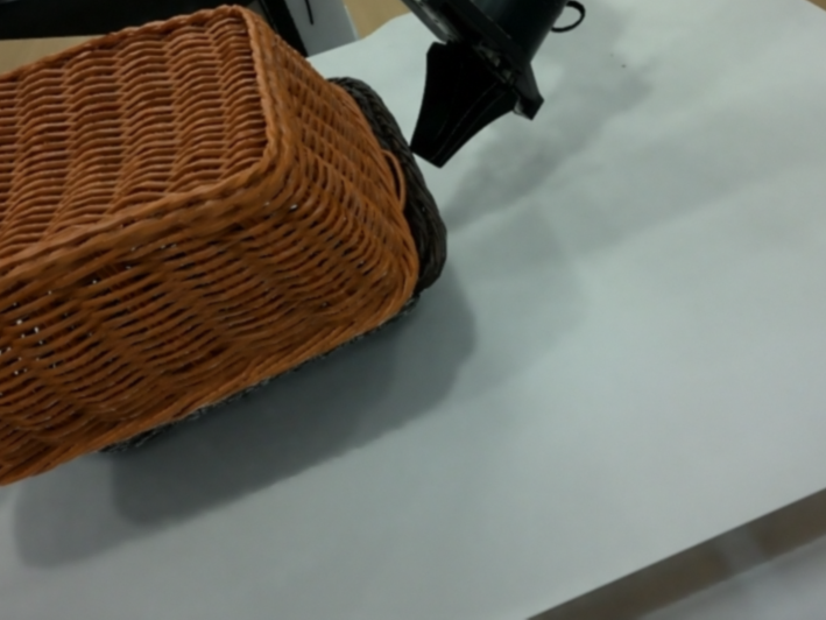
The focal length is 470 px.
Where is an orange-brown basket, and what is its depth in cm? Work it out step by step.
Location: (161, 110)
Endpoints: (17, 67), (160, 424)
Span in pixels = √((160 − 17)² + (424 − 67)²) = 385 px
Actual span ≈ 18.4 cm
Depth = focal length × actual span ÷ span in pixels = 470 × 18.4 ÷ 385 = 22.5 cm
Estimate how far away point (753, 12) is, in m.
0.492
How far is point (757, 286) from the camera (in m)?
0.321
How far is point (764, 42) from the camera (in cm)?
46.2
